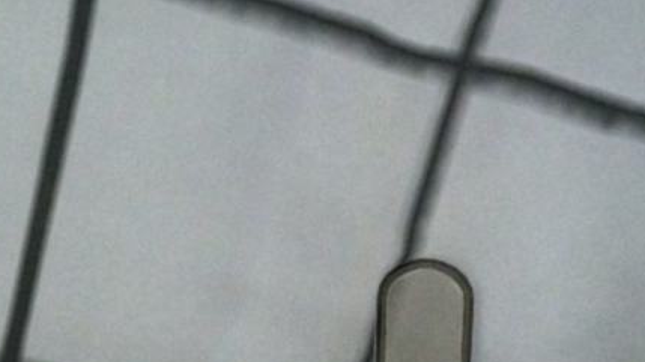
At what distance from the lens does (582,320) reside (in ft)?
0.527

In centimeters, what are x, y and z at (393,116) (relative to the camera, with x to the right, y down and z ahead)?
(0.7, -0.7, 15.4)

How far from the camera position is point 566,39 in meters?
0.150

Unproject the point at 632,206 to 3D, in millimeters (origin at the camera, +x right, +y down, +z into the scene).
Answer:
(32, 3, 156)

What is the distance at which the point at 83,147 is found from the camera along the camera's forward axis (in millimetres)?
158

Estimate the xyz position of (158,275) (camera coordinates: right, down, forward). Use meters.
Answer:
(-0.017, 0.010, 0.162)

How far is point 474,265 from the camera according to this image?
0.159 meters

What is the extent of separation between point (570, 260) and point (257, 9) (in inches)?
1.65

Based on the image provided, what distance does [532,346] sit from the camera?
16.2cm

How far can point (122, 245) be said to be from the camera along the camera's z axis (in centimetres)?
16.2

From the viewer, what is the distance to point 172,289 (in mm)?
163

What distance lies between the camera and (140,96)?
155 mm

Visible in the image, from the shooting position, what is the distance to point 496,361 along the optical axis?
0.163 meters
